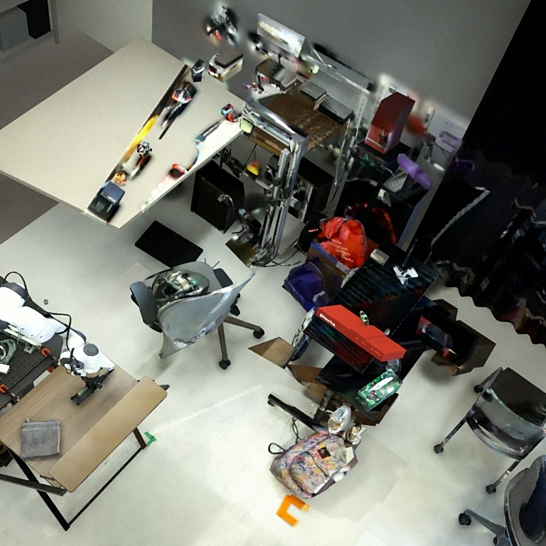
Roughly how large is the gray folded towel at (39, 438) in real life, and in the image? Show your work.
True span ≈ 17.1 cm
Edges: (21, 438), (59, 438)
Apparent span = 59 − 21 = 38 px
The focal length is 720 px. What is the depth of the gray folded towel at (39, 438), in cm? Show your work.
Depth = focal length × true span ÷ apparent span = 720 × 17.1 ÷ 38 = 324.0 cm
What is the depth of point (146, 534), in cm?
383.0
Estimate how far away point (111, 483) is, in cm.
396.2
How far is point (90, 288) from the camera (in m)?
4.69
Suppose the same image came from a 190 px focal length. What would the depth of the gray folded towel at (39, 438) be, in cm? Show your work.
Depth = focal length × true span ÷ apparent span = 190 × 17.1 ÷ 38 = 85.5 cm
